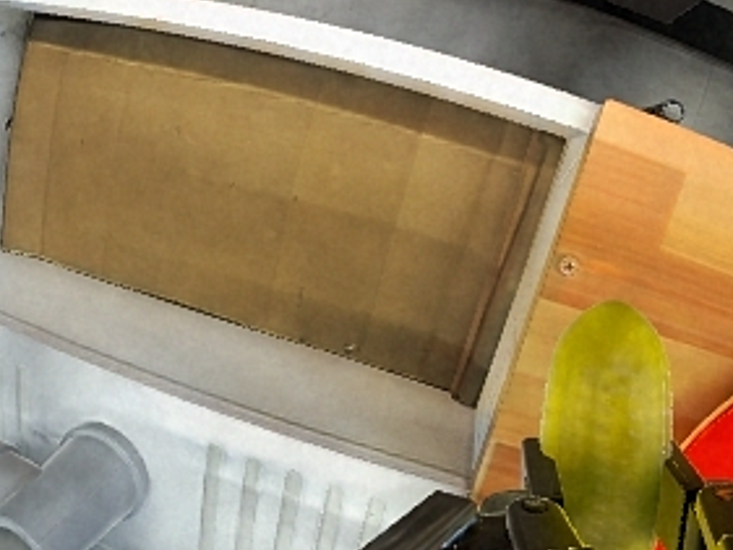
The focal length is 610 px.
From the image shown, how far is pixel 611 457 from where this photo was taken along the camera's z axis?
12.5 centimetres

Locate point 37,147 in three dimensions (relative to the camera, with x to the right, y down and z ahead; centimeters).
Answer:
(-20.8, -8.1, 34.3)

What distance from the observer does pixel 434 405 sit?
0.31 metres

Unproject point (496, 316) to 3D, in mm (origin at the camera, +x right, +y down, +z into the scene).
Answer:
(66, 21, 303)

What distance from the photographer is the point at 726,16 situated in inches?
24.42

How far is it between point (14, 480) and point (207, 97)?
0.684 feet

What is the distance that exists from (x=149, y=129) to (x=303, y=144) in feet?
0.30

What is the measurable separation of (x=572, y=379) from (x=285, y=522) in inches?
6.76

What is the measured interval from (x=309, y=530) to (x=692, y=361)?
0.18 m

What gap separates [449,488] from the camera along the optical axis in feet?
0.77

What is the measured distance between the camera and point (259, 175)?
0.32 metres

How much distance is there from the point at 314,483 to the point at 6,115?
291 millimetres

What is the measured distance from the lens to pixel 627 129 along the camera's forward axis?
19.4 centimetres

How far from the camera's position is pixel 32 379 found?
0.27 m

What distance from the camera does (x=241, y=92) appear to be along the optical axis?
1.024 feet

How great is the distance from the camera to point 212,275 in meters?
0.34

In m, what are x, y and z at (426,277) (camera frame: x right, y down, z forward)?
(0.031, 0.001, 0.317)
